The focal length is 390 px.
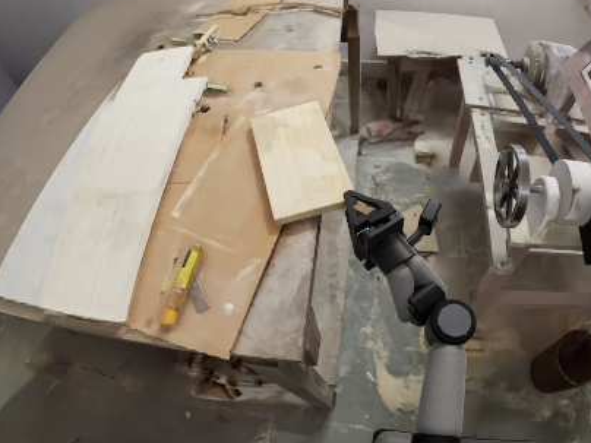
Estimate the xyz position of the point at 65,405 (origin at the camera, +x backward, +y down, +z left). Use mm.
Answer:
(-1238, 710, 924)

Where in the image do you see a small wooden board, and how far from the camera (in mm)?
(296,170), 652 mm

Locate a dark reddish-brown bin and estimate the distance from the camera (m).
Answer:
(575, 351), 0.963 m

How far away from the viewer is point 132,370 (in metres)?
1.283

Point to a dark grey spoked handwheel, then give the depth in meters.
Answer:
(522, 177), 0.528 meters

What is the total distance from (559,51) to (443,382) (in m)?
0.969

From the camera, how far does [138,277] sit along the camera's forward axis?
0.608 meters

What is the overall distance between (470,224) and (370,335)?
22.68 inches

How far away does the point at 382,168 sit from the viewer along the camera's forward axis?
1578 mm

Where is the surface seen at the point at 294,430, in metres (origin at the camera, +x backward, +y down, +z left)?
(-1.097, 0.650, 0.011)

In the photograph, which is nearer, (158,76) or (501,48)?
(158,76)

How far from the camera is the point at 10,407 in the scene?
1.255 m

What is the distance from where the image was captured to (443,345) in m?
0.457

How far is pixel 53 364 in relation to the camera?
1.338 metres

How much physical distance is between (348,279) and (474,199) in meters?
0.606

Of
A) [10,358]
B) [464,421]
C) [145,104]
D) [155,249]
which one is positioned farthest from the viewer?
[10,358]

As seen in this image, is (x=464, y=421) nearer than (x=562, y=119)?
No

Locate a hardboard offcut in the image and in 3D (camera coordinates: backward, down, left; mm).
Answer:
(233, 27), at (-1000, -547, 182)

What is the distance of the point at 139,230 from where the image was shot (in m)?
0.651

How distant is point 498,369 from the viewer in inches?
42.58

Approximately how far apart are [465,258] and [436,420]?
1.016 metres

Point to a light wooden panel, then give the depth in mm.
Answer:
(69,224), 693 mm
